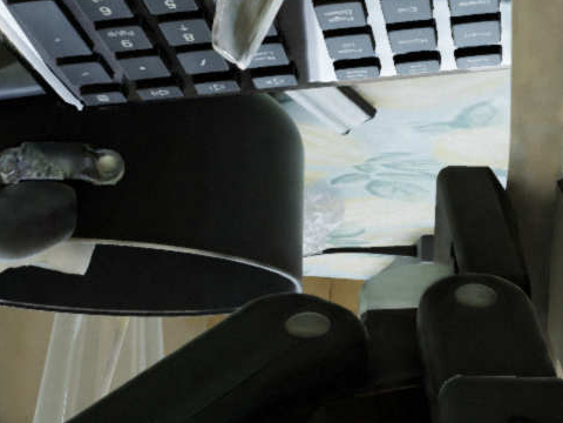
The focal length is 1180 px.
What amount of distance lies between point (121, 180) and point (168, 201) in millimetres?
20

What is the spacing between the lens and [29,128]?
46.0 centimetres

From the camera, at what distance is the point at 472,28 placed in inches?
13.48

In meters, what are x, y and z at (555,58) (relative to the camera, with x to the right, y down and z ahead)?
(0.037, -0.021, 0.157)

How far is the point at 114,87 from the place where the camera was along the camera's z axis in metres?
0.38

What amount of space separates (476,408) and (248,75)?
284 mm

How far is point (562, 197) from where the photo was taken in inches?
6.16

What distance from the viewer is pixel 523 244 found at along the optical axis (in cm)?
16.5

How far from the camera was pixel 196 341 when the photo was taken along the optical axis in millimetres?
117

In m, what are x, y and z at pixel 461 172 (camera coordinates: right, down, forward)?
(0.025, -0.005, 0.162)

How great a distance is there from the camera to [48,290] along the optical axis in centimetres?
61.9

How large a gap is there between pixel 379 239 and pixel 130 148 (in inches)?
15.78

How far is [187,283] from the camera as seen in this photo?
62.3cm

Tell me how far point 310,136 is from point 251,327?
484 millimetres

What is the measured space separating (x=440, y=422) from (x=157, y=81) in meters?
0.28

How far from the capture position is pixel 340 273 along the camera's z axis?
0.97 m

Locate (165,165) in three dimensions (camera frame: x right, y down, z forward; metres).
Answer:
(-0.045, -0.018, 0.463)
